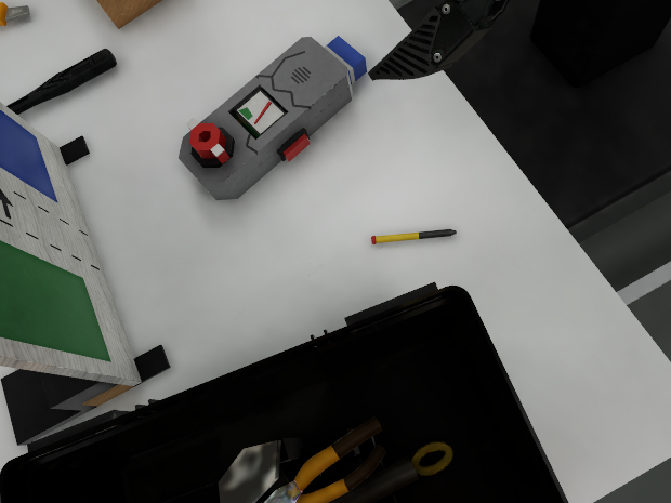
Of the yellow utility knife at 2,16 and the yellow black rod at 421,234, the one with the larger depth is the yellow utility knife.
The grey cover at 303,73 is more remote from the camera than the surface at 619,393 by 0.098 m.
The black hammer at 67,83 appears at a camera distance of 0.642 m.
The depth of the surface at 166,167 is 0.604 m.
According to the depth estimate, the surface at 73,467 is 0.433 m from the camera.
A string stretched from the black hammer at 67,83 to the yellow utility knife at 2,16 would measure 0.167 m.
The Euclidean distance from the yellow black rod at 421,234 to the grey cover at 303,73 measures 0.207 m.
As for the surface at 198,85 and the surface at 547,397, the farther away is the surface at 198,85.
